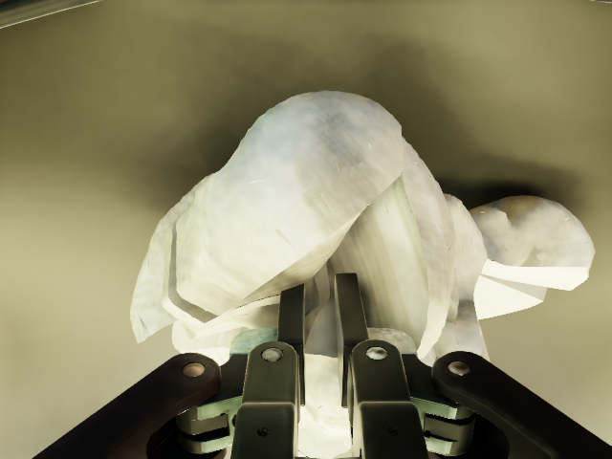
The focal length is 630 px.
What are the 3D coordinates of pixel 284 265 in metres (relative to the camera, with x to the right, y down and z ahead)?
(-0.005, 0.008, 0.149)

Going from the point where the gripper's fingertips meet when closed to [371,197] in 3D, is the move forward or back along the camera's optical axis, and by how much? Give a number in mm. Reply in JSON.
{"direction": "back", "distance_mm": 35}

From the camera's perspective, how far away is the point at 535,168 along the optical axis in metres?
0.249

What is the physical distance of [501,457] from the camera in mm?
148

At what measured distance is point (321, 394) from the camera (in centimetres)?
18.4

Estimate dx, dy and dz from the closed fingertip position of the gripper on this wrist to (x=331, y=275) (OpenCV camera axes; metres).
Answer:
(0.004, -0.007, 0.001)

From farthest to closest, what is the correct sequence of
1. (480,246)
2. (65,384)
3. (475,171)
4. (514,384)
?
(65,384)
(475,171)
(480,246)
(514,384)

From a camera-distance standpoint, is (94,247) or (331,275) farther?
(94,247)

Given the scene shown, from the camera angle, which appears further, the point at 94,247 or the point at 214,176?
the point at 94,247

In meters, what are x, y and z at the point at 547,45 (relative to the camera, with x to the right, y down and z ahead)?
(0.079, -0.060, 0.207)

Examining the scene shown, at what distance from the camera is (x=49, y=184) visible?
26.5cm

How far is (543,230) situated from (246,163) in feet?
0.463

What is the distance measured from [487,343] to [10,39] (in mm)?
277

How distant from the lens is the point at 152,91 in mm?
226

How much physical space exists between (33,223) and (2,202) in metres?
0.017

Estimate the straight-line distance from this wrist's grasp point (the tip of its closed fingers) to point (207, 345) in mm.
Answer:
57

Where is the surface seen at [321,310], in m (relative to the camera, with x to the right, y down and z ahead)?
(0.005, 0.024, 0.187)

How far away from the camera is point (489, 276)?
248mm

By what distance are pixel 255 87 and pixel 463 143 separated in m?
0.081

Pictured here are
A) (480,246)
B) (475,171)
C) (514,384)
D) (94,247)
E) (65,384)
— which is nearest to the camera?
(514,384)

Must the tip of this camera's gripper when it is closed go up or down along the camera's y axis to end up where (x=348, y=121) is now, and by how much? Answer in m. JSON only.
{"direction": "up", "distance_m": 0.051}

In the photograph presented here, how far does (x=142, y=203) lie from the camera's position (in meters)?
0.272

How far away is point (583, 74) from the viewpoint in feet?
0.705

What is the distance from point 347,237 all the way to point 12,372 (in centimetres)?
29.8

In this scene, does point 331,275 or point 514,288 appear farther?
point 514,288

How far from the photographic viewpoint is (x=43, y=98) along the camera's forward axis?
0.754 ft

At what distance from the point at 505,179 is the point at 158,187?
14.2 centimetres
